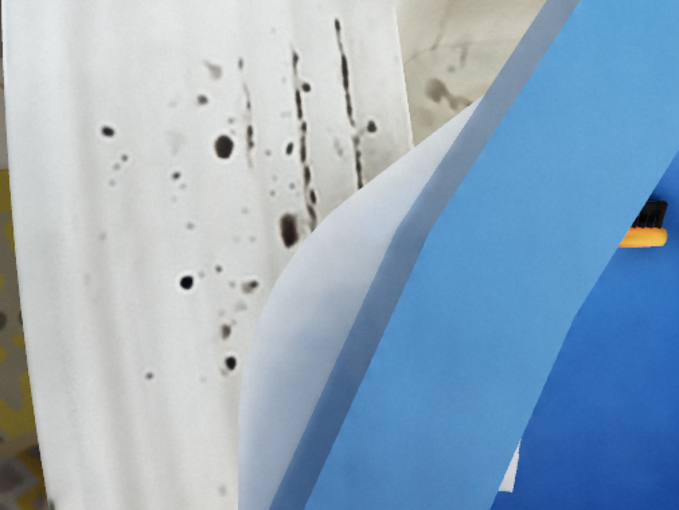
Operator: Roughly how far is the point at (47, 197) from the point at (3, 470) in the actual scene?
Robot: roughly 887 mm
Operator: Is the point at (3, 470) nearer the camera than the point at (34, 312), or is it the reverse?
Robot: Looks like the point at (34, 312).
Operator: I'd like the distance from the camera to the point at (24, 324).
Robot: Somewhere near 320 mm.
